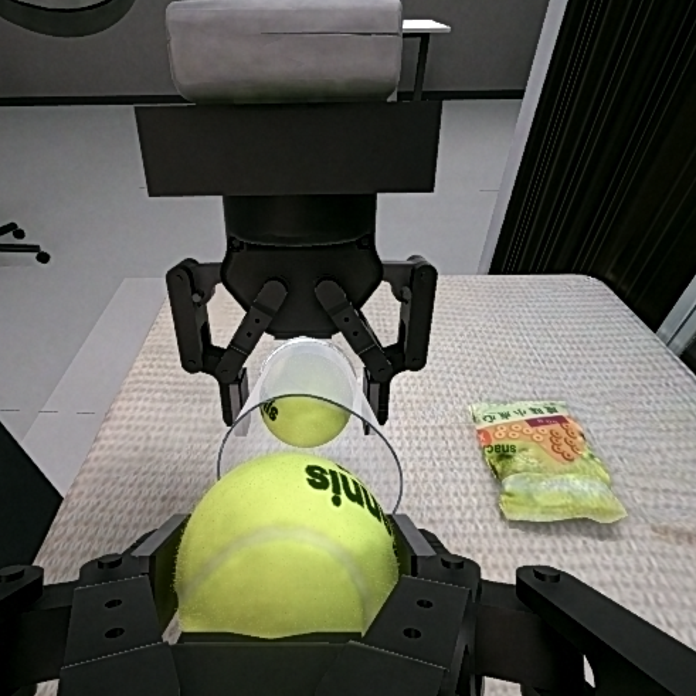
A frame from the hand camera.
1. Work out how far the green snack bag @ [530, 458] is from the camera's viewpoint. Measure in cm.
About 35.0 centimetres.
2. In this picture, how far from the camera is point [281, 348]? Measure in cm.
About 30.4 centimetres.
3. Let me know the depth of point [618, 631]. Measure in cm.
About 7.2 centimetres.
